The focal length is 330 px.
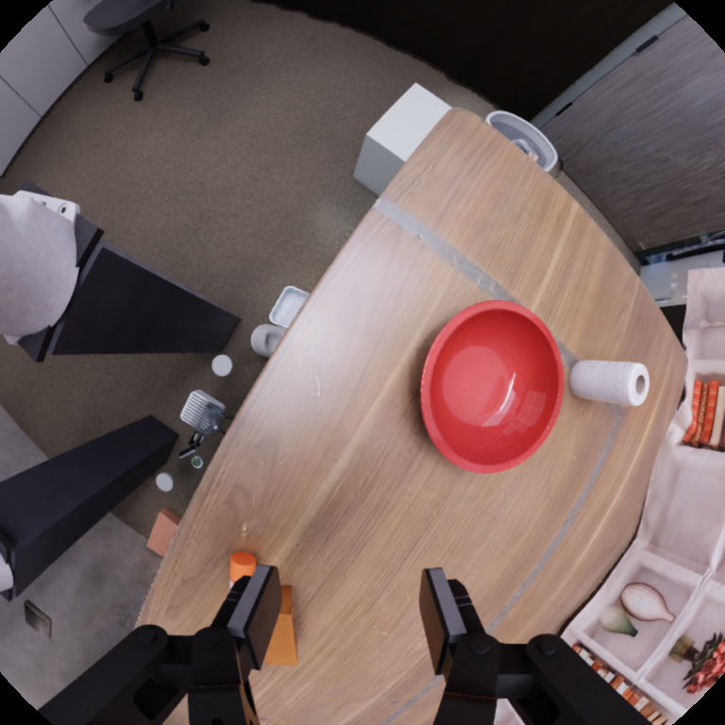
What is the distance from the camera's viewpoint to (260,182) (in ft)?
3.640

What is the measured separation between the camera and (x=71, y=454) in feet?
1.821

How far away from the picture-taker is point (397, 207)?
32.1 cm

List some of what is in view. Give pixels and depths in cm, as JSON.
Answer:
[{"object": "white roll", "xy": [620, 379], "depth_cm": 28.0}, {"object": "red bowl", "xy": [475, 367], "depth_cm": 33.8}]

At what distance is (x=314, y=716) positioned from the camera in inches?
12.78

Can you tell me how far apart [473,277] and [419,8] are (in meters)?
1.613

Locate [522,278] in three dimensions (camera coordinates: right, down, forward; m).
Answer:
(0.189, -0.100, 0.349)

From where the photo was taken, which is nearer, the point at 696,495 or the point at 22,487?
the point at 696,495

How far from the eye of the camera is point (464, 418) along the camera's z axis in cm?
33.7

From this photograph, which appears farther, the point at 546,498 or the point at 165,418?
the point at 165,418

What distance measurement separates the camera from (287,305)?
45.07 inches

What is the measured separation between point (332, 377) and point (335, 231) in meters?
0.994

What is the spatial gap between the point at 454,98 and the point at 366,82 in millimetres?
451

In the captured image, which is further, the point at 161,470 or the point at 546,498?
the point at 161,470

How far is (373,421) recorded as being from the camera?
32.3cm

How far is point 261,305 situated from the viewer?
1131 millimetres

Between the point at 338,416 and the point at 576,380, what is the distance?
294mm

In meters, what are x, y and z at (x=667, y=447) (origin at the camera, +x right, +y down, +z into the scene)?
(0.557, 0.156, 0.401)
